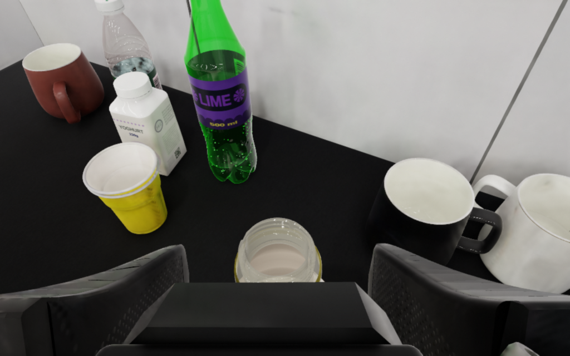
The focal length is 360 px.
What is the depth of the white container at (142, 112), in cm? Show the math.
Actual size: about 13.5 cm
Edges: (126, 72), (167, 175)
Size in pixels = sqrt((167 - 126)^2 + (175 - 72)^2) = 111 px
Distance from the camera = focal length * actual size / size in pixels = 360 * 13.5 / 111 = 43.8 cm
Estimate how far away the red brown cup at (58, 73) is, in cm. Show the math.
Actual size: about 11.7 cm
Edges: (42, 46), (84, 115)
Size in pixels = sqrt((84 - 42)^2 + (115 - 46)^2) = 81 px
Distance from the camera = focal length * actual size / size in pixels = 360 * 11.7 / 81 = 52.0 cm
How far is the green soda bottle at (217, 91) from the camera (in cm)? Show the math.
Actual size: about 5.9 cm
Edges: (192, 94), (249, 88)
Size in pixels = sqrt((249 - 192)^2 + (94 - 88)^2) = 57 px
Distance from the camera = focal length * actual size / size in pixels = 360 * 5.9 / 57 = 37.3 cm
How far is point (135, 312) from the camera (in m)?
0.08
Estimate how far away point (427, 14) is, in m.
0.35
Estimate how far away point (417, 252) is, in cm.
34.1
